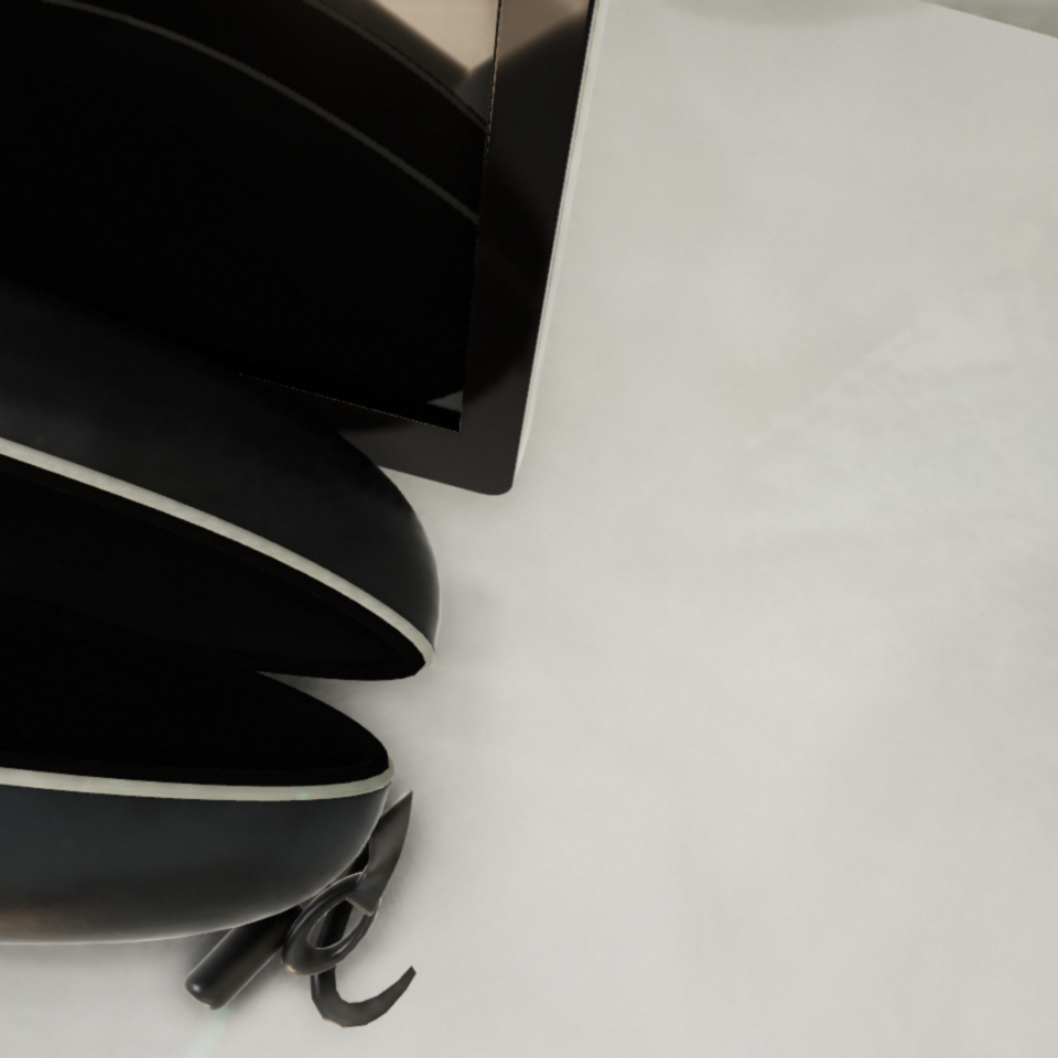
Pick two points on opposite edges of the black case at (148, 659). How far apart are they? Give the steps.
Real size ≈ 8.1 cm
Edges: (129, 942), (171, 341)
Size in pixels = √((171 - 129)² + (942 - 341)²) = 602 px
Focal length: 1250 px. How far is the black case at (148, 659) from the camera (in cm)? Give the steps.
Distance = focal length × real size / size in pixels = 1250 × 8.1 / 602 = 16.8 cm
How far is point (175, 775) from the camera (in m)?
0.161
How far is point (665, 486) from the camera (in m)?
0.249
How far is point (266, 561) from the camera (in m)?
0.166
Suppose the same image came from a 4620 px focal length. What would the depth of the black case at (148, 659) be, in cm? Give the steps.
Distance = focal length × real size / size in pixels = 4620 × 8.1 / 602 = 62.2 cm
